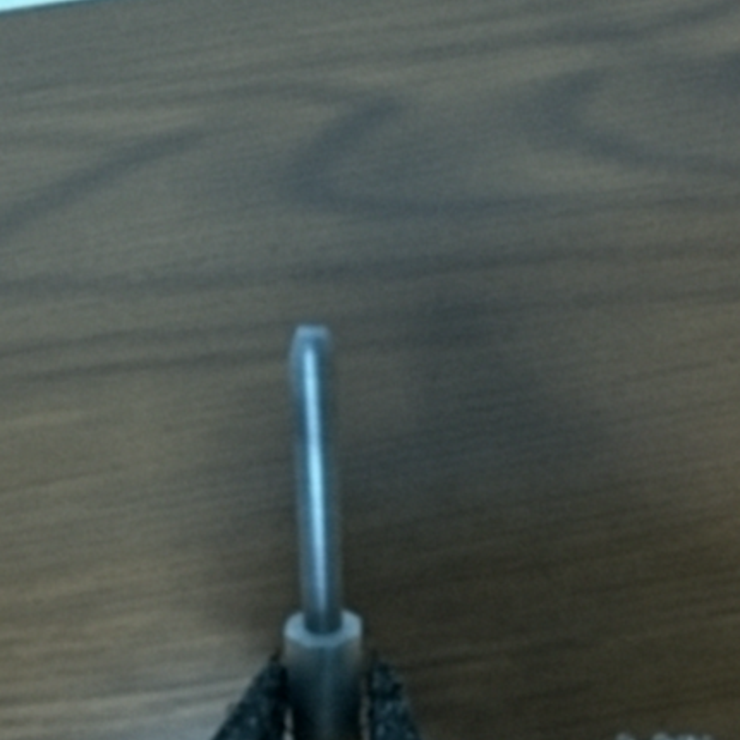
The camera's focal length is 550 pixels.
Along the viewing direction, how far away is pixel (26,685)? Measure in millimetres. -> 152 millimetres
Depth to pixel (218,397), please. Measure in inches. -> 7.7 inches
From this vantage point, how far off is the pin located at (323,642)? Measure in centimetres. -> 8.1 centimetres
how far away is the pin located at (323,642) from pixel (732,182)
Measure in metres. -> 0.224 metres
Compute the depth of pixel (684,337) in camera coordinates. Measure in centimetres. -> 19.9 centimetres
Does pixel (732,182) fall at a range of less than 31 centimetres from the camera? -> Yes
